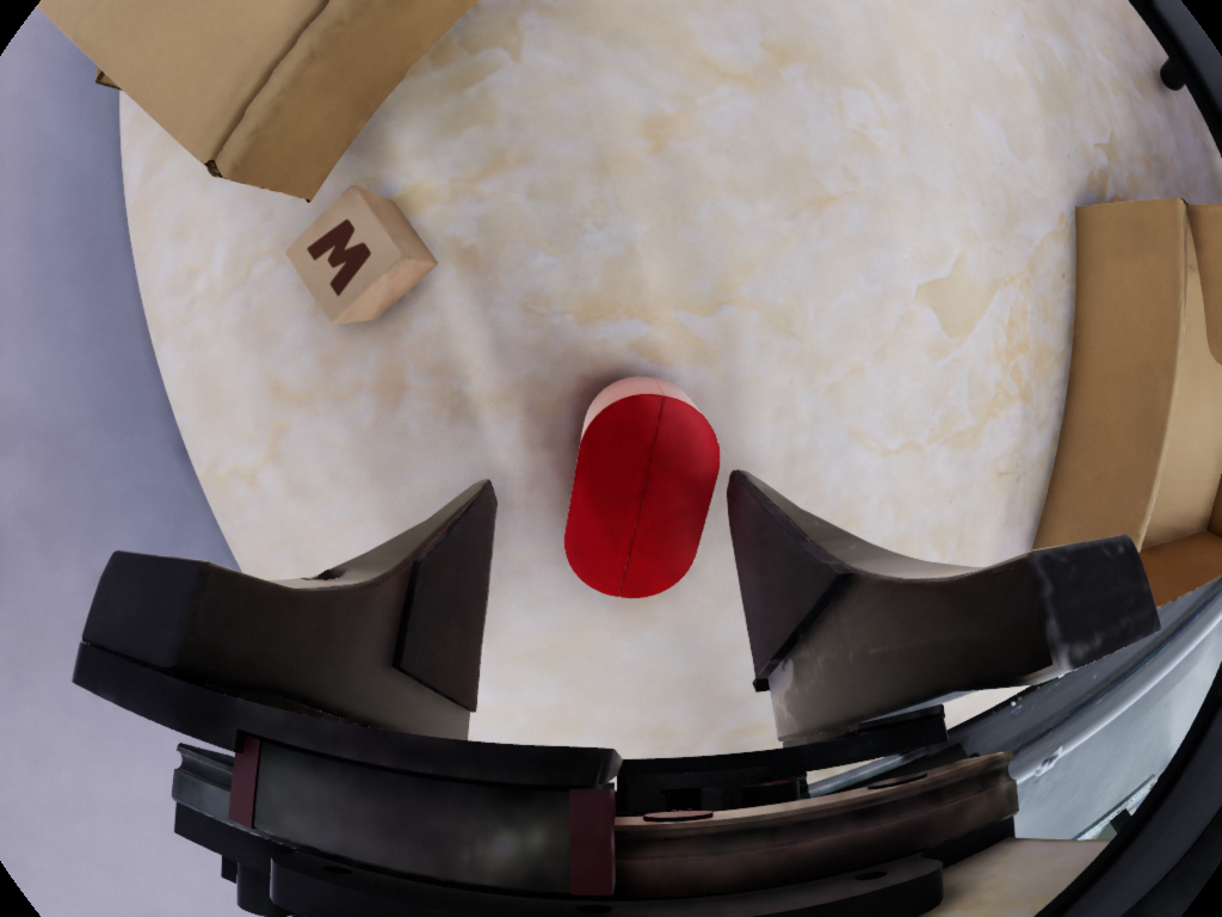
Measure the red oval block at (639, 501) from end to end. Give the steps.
Physical size ≈ 6.6 cm
Opposite edges: (621, 596), (664, 381)
Size in the image = √((664 - 621)² + (596 - 381)²) = 219 px
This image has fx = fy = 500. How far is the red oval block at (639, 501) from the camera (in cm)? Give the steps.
Depth = focal length · physical size / size in the image = 500 · 6.6 / 219 = 15.1 cm
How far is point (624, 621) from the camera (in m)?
0.193
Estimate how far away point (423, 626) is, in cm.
8.9
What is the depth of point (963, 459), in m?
0.173
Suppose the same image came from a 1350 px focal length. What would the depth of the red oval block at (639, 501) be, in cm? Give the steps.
Depth = focal length · physical size / size in the image = 1350 · 6.6 / 219 = 40.7 cm
